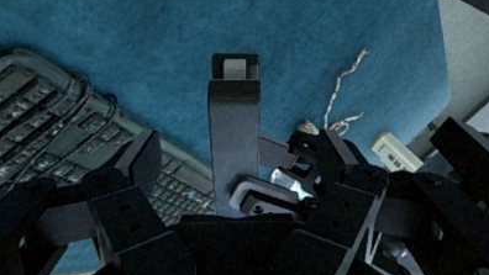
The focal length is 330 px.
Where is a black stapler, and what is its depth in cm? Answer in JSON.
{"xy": [242, 158], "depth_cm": 18.5}
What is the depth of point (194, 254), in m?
0.077
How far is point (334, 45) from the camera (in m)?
0.484
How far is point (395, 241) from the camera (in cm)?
20.4
